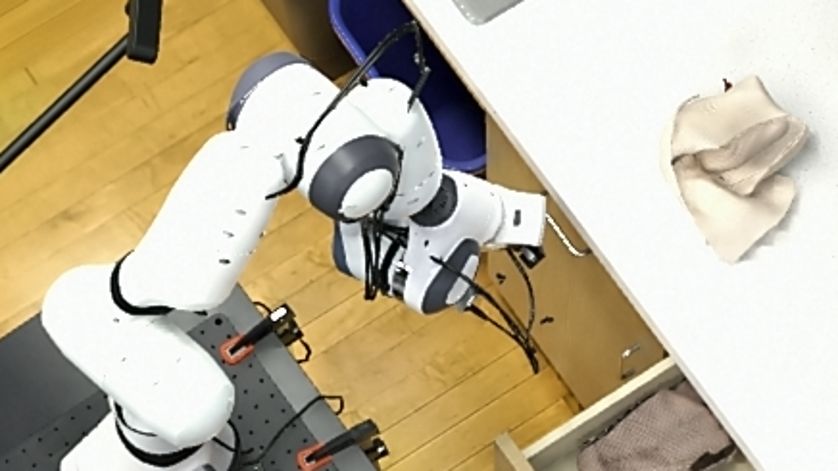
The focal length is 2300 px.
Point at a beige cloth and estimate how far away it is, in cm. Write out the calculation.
Pixel: (758, 127)
Edge pixels: (681, 205), (787, 112)
Size in the image = sqrt((787 - 681)^2 + (205 - 112)^2) = 141 px
Actual size: about 18.0 cm
Depth = focal length * actual size / size in the image = 2300 * 18.0 / 141 = 293.6 cm
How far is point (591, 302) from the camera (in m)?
3.275
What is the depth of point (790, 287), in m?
2.930
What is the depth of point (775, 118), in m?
2.936
